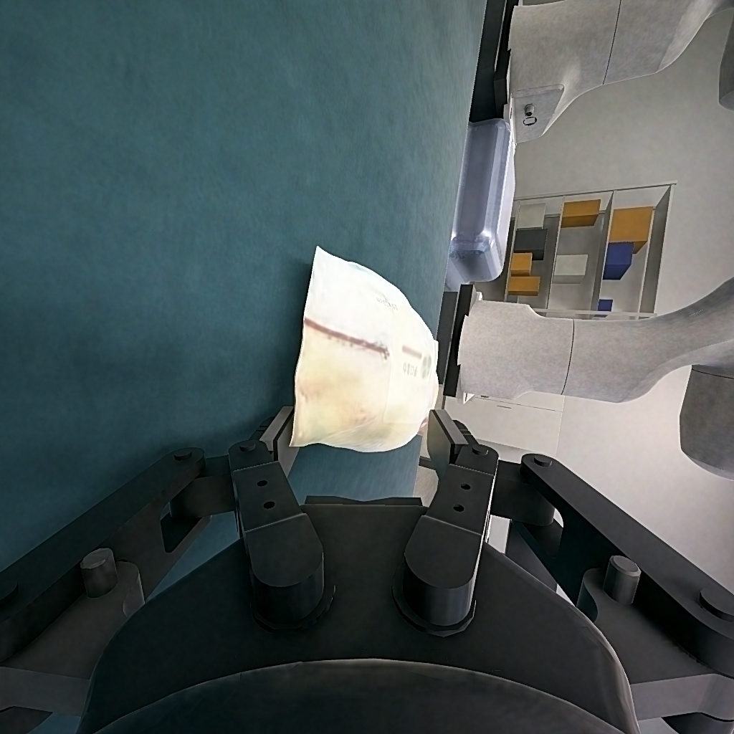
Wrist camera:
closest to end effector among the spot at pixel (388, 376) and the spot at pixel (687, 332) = The spot at pixel (388, 376)
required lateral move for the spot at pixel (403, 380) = Right
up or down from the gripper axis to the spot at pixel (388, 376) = Up
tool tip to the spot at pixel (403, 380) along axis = 3.4 centimeters
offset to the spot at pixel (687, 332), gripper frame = Right by 36.8 centimeters / up by 1.6 centimeters / forward by 21.6 centimeters
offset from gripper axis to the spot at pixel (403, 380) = Right by 2.3 centimeters / up by 1.3 centimeters
